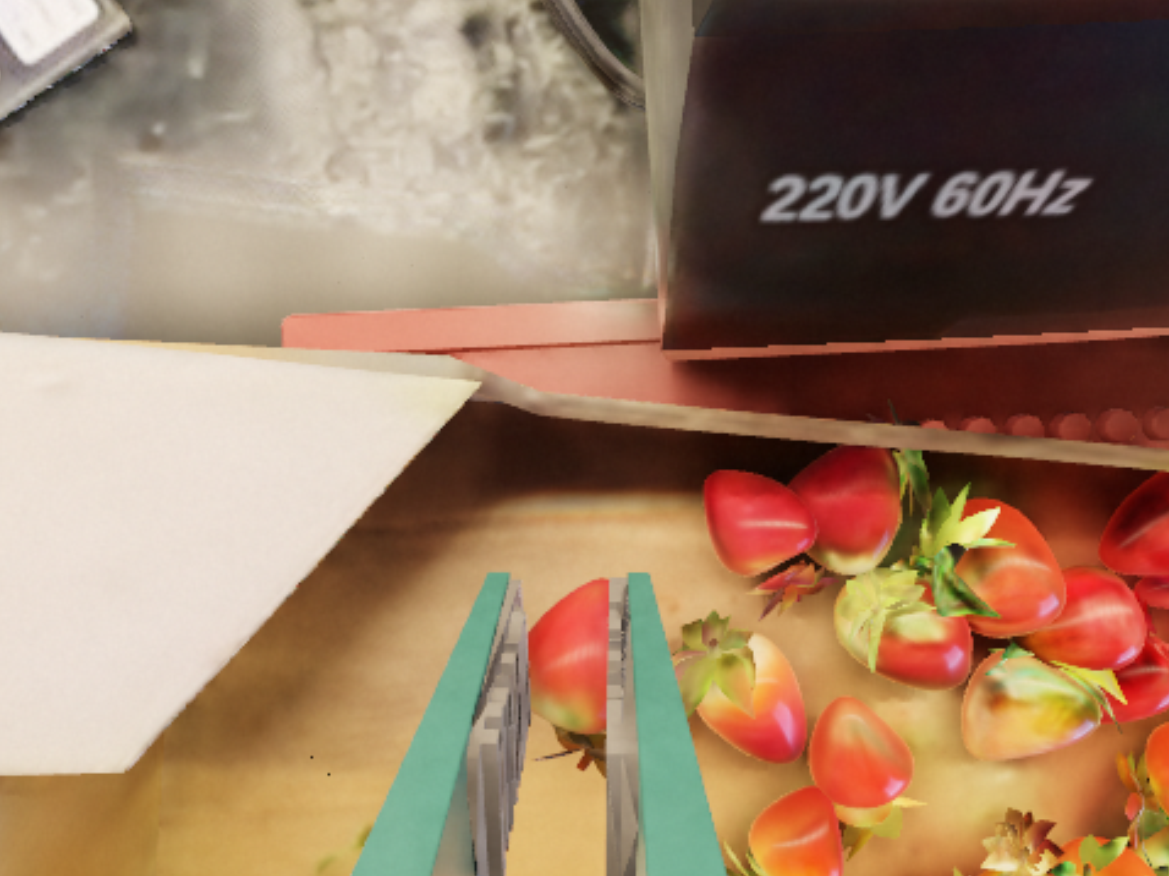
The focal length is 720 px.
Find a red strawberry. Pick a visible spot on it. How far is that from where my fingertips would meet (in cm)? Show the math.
Where the fingertips would meet: pixel (569, 635), depth: about 13.4 cm
Red strawberry: pixel (876, 776), depth: about 16.5 cm
Forward = object depth - fingertip depth = 16.5 - 13.4 = 3.1 cm
Right of the fingertips: about 6.8 cm
Down from the fingertips: about 4.0 cm
Distance = sqrt(forward^2 + right^2 + down^2) = sqrt(3.1^2 + 6.8^2 + 4.0^2) = 8.5 cm
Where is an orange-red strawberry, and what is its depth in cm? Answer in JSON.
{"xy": [810, 862], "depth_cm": 16.5}
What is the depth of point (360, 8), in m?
0.190
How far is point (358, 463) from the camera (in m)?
0.113
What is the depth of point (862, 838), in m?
0.175
